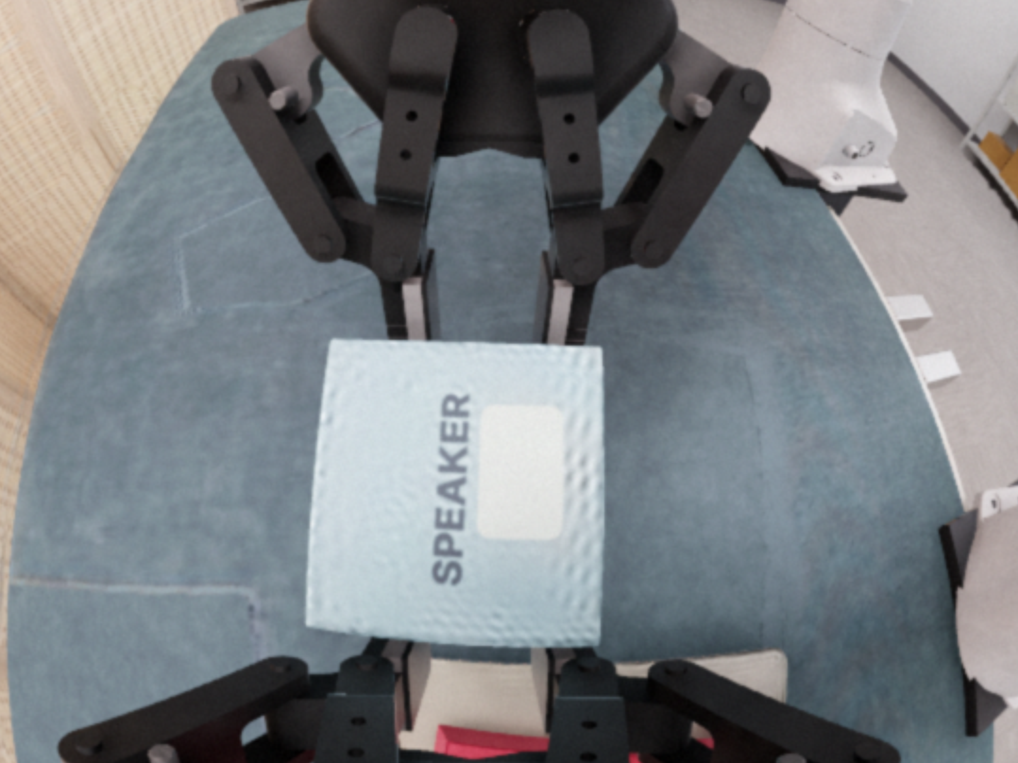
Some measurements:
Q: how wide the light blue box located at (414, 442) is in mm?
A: 68
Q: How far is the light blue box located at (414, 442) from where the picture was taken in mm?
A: 111
